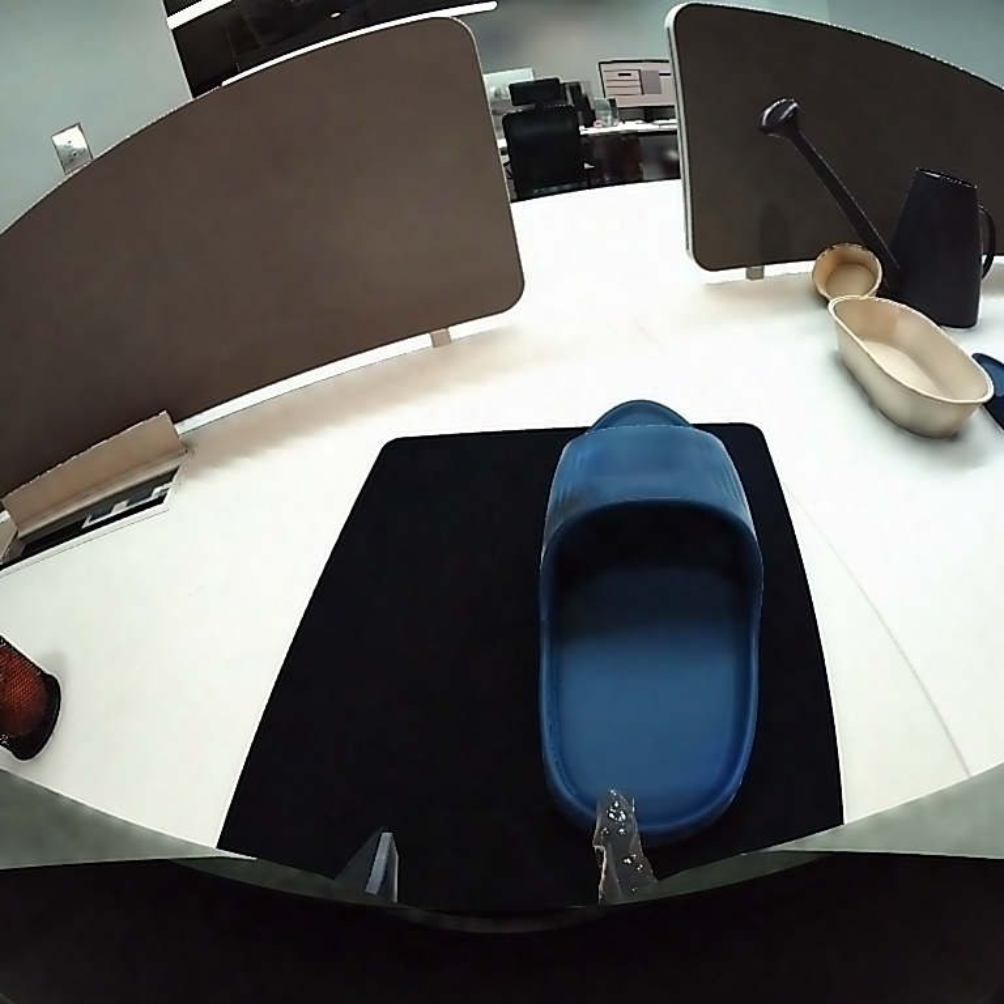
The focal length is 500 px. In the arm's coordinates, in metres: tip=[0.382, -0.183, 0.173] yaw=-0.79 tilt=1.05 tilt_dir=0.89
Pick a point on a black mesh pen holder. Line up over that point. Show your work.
Black mesh pen holder: pixel (35, 739)
Where the gripper would land: (544, 869)
Offset right in the picture ≈ -0.385 m
Offset up in the picture ≈ 0.026 m
Picture right, in the arm's axes = (cos(yaw), sin(yaw)) = (cos(-0.79), sin(-0.79)) = (0.704, -0.710)
Picture up, in the arm's axes = (-sin(yaw), cos(yaw)) = (0.710, 0.704)
Move = offset right × picture right + offset up × picture up = -0.385 × (0.704, -0.710) + 0.026 × (0.710, 0.704) = (-0.253, 0.292) m
New position = tip + move = (0.382, -0.183) + (-0.253, 0.292) = (0.129, 0.109) m
Length of the move = √((-0.253)² + 0.292²) = 0.386 m
Already lined up (within 0.02 m)? 0.386 ≥ 0.02, so no
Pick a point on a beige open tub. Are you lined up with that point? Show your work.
Beige open tub: pixel (896, 379)
Where the gripper would land: (544, 869)
Offset right in the picture ≈ 0.281 m
Offset up in the picture ≈ 0.244 m
Picture right, in the arm's axes = (cos(yaw), sin(yaw)) = (cos(-0.79), sin(-0.79)) = (0.704, -0.710)
Picture up, in the arm's axes = (-sin(yaw), cos(yaw)) = (0.710, 0.704)
Move = offset right × picture right + offset up × picture up = 0.281 × (0.704, -0.710) + 0.244 × (0.710, 0.704) = (0.371, -0.028) m
New position = tip + move = (0.382, -0.183) + (0.371, -0.028) = (0.753, -0.211) m
Length of the move = √(0.371² + (-0.028)²) = 0.372 m
Lined up (within 0.02 m)? 0.372 ≥ 0.02, so no
